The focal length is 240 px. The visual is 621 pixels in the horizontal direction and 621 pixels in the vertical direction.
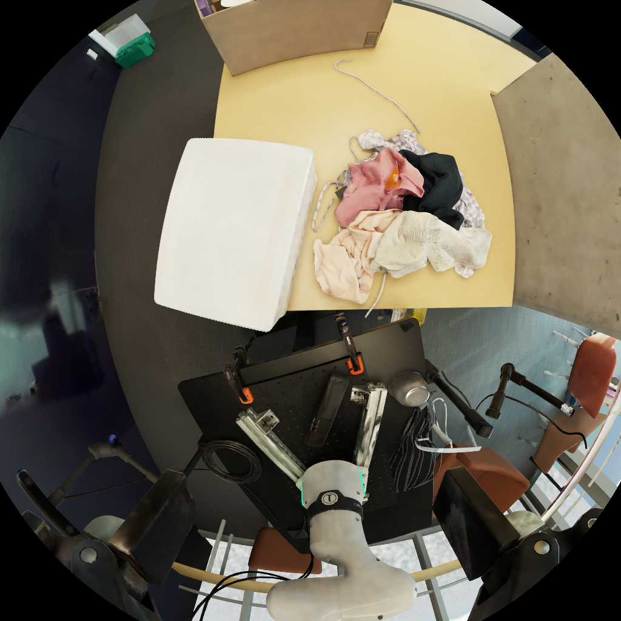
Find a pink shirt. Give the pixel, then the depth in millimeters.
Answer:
(370, 193), 482 millimeters

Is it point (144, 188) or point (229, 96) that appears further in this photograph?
point (144, 188)

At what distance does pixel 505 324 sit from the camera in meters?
1.372

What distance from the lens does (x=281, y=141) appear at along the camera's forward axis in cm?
52.2

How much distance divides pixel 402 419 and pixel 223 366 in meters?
1.190

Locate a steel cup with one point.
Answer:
(409,390)

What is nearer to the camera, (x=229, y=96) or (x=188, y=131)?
(x=229, y=96)

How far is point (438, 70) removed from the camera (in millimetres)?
442

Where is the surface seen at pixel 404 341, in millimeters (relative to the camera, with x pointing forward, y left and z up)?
(509, -208, -69)

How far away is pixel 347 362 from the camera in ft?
1.663

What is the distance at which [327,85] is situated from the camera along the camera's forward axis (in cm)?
47.9

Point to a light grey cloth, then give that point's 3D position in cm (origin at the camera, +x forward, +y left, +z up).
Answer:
[414,228], at (45.0, -21.3, 16.8)

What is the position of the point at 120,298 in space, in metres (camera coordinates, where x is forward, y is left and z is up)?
(1.358, 1.333, 0.087)

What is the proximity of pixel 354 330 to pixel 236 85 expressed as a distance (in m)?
1.287

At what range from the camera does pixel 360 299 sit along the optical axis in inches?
22.29

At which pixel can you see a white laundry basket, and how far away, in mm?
(268,194), 412 mm

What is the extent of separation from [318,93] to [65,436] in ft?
6.955

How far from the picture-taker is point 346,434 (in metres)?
0.545

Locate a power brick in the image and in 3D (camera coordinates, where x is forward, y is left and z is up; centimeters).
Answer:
(321, 427), at (50.9, -2.4, -26.4)

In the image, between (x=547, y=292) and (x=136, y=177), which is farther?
(x=136, y=177)

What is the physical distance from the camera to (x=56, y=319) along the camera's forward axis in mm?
927

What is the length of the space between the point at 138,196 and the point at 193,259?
1.363m

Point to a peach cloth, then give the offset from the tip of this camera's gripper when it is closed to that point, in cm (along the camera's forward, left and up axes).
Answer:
[354, 279], offset (46.7, -9.7, 13.3)
